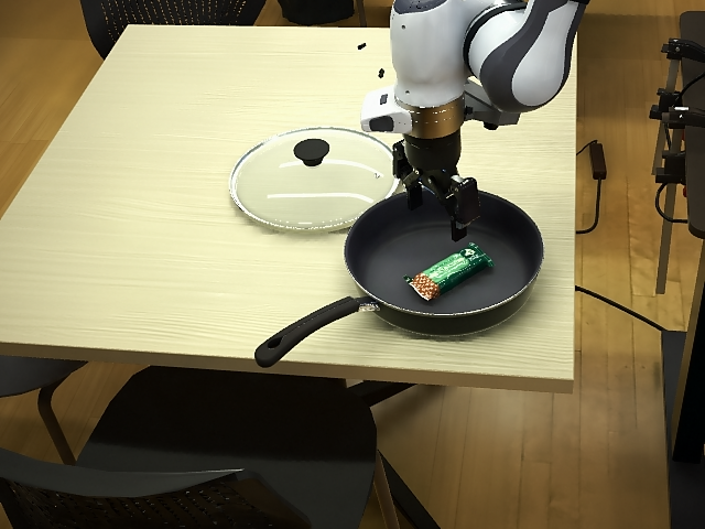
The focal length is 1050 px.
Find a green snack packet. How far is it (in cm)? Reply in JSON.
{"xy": [430, 280], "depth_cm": 145.9}
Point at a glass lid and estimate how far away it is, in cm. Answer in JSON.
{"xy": [299, 196], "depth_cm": 161.8}
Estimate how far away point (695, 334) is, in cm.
177.2
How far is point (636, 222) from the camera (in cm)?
268.3
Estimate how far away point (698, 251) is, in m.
2.581
